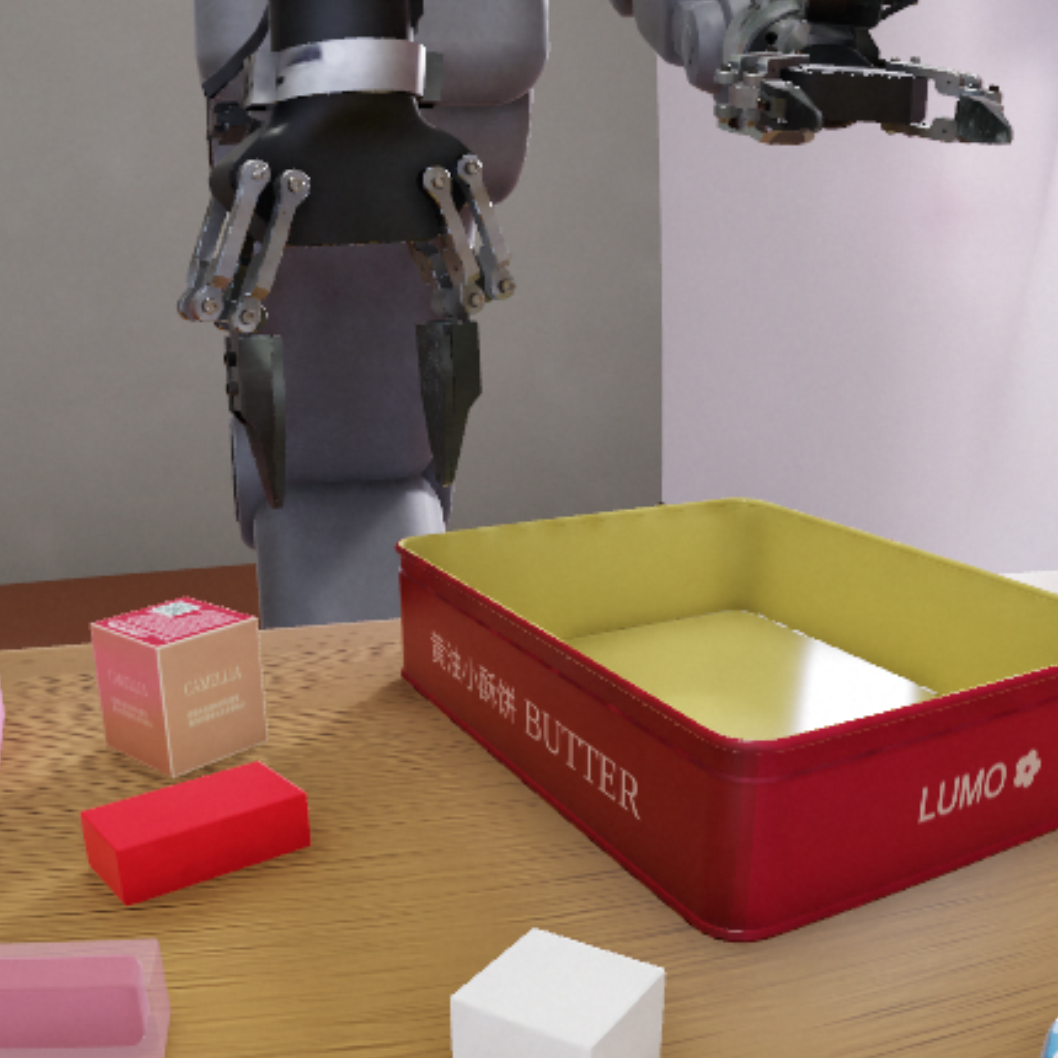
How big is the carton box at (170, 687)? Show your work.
Actual size ≈ 5.9 cm
Edge pixels: (101, 697), (262, 676)
Size in the image = sqrt((262 - 101)^2 + (697 - 676)^2) = 162 px
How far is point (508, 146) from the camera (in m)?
0.687
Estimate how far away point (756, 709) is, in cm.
42.8
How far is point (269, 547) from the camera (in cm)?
100.6
